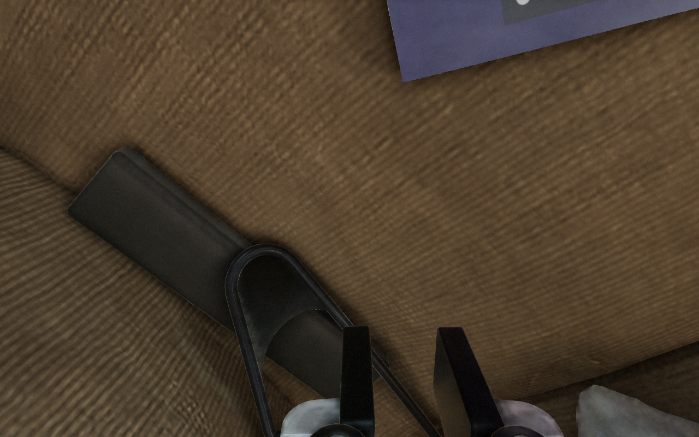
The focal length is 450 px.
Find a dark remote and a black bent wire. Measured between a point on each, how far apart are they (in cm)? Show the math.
Dark remote: at (173, 219), depth ≈ 23.5 cm
Black bent wire: at (250, 293), depth ≈ 24.0 cm
Offset in the image plane ≈ 5.5 cm
Depth offset = 24.0 - 23.5 = 0.5 cm
Distance = sqrt(offset in the image plane^2 + depth offset^2) = sqrt(5.5^2 + 0.5^2) = 5.5 cm
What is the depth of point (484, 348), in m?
0.255
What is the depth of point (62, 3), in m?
0.203
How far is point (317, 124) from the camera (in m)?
0.203
